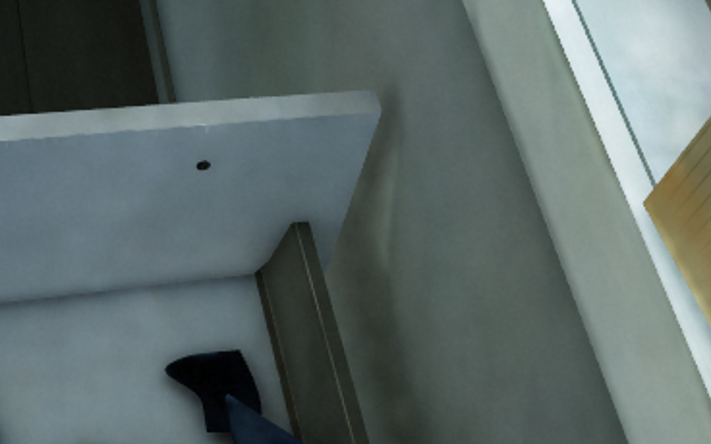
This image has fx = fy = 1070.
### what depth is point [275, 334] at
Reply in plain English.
Looks like 78.0 cm.

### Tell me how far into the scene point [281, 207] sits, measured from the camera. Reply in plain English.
74.1 cm from the camera.

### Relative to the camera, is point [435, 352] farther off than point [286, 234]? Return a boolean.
false

